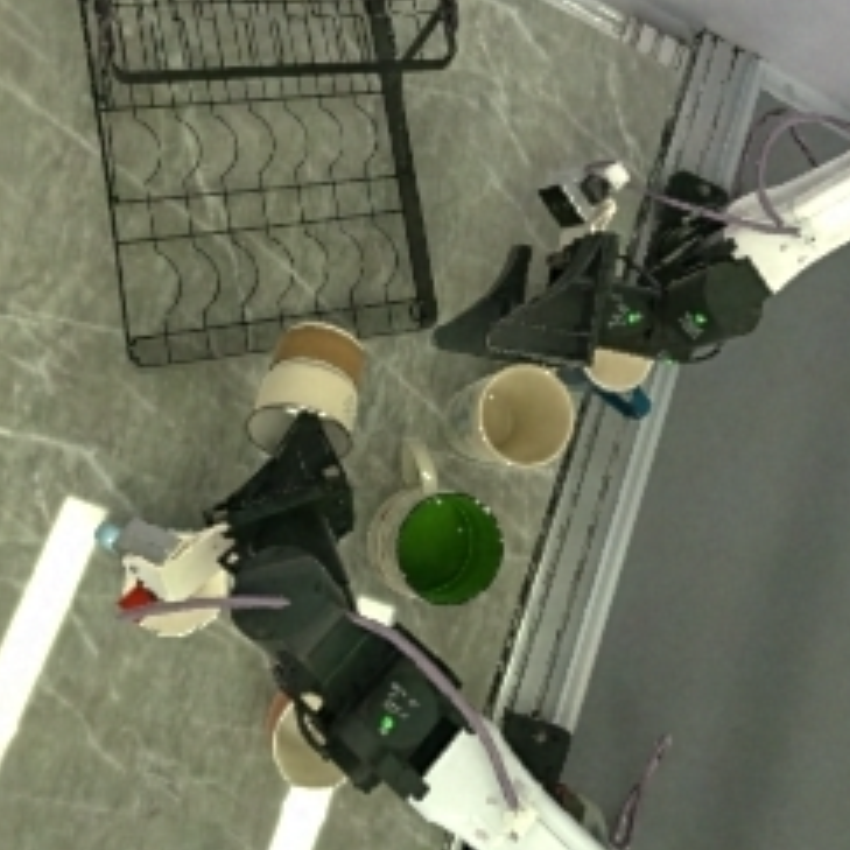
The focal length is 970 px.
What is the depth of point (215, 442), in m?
0.92
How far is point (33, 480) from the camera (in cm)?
86.2
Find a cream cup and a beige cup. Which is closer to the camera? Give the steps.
Cream cup: pixel (334, 362), depth: about 71.1 cm
Beige cup: pixel (508, 400), depth: about 100.0 cm
Comparison: 71.1 < 100.0
Answer: cream cup
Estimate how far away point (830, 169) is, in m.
0.87
